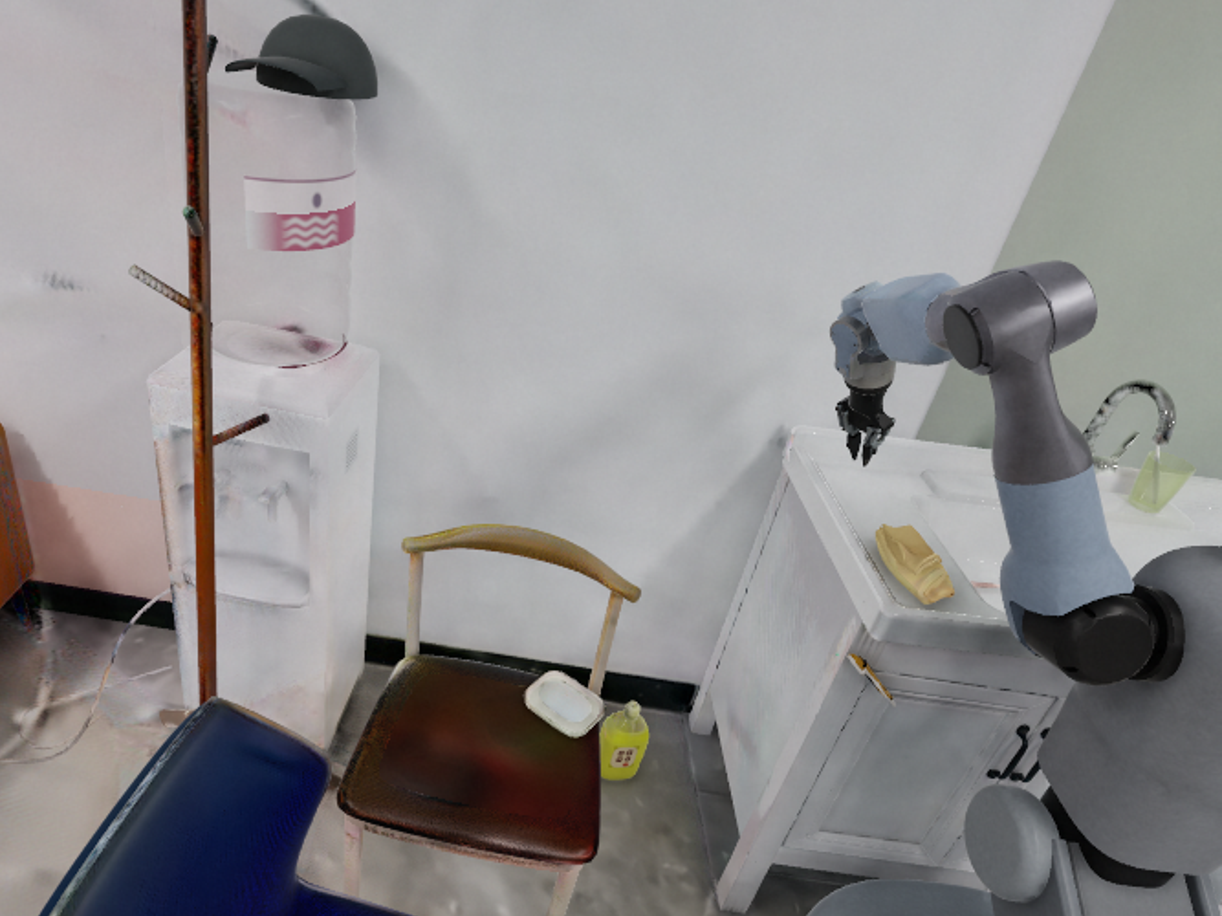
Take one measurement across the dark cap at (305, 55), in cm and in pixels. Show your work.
Actual span ≈ 12.2 cm
Opposite edges: (299, 95), (312, 14)
Span in pixels = √((312 − 299)² + (95 − 14)²) = 82 px
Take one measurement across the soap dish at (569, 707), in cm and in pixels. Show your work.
Actual span ≈ 12.6 cm
Opposite edges: (535, 681), (593, 725)
Span in pixels = √((593 − 535)² + (725 − 681)²) = 73 px
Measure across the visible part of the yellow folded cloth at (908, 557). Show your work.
Actual span ≈ 14.8 cm
Opposite edges: (880, 526), (944, 597)
Span in pixels = √((944 − 880)² + (597 − 526)²) = 96 px
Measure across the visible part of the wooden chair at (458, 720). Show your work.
Actual span ≈ 38.2 cm
Opposite edges: (377, 699), (600, 757)
Span in pixels = √((600 − 377)² + (757 − 699)²) = 230 px
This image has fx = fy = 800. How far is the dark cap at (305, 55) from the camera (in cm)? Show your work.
Depth = focal length × actual span / span in pixels = 800 × 12.2 / 82 = 119.0 cm
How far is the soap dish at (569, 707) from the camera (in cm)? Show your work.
Depth = focal length × actual span / span in pixels = 800 × 12.6 / 73 = 138.1 cm
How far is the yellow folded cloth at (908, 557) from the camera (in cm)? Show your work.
Depth = focal length × actual span / span in pixels = 800 × 14.8 / 96 = 123.3 cm
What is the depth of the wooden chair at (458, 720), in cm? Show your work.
Depth = focal length × actual span / span in pixels = 800 × 38.2 / 230 = 132.9 cm
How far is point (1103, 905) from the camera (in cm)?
98.9
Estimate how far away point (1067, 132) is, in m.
1.398
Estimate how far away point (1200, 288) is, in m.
1.515
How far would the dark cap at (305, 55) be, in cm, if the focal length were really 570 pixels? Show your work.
Depth = focal length × actual span / span in pixels = 570 × 12.2 / 82 = 84.8 cm
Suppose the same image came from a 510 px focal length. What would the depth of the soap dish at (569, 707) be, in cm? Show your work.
Depth = focal length × actual span / span in pixels = 510 × 12.6 / 73 = 88.0 cm
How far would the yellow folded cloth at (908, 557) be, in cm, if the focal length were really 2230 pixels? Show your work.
Depth = focal length × actual span / span in pixels = 2230 × 14.8 / 96 = 343.8 cm
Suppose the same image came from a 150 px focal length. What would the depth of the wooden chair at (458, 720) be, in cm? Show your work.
Depth = focal length × actual span / span in pixels = 150 × 38.2 / 230 = 24.9 cm
